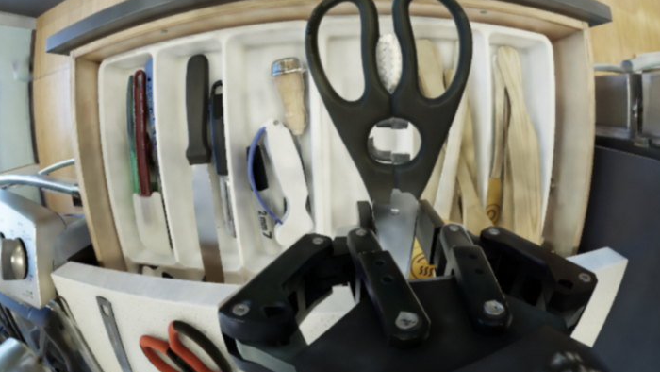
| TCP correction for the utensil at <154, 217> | Left by 27.1 centimetres; down by 8.0 centimetres |
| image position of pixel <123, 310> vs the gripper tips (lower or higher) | Lower |
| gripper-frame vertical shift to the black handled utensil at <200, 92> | Up by 7.4 centimetres |
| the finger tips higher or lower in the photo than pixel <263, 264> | Higher |
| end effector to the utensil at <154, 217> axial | 14.3 centimetres |
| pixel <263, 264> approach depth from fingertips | 13.5 centimetres |
